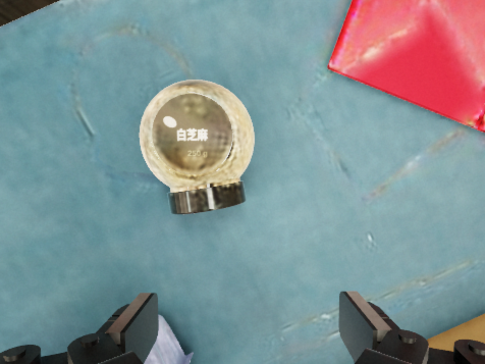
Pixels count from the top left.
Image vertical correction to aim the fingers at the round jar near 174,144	Up.
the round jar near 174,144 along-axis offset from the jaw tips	85 mm.
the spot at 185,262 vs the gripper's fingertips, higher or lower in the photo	Higher.
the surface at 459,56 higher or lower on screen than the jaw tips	Higher.
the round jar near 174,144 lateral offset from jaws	54 mm left.
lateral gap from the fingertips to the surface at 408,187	162 mm right.
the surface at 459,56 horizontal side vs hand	Right.
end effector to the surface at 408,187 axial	164 mm.
